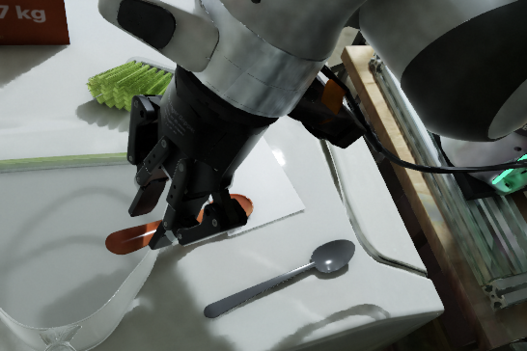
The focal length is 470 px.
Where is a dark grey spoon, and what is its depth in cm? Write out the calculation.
Position in the image: (322, 259)
Edge pixels: (208, 318), (354, 244)
Span in the image = √((354 - 208)² + (318 - 244)²) = 164 px
Real span ≈ 17.7 cm
Depth = focal length × real span / span in the image = 470 × 17.7 / 164 = 50.7 cm
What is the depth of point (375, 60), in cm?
88.7
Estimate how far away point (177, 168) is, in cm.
35.1
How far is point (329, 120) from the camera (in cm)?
34.2
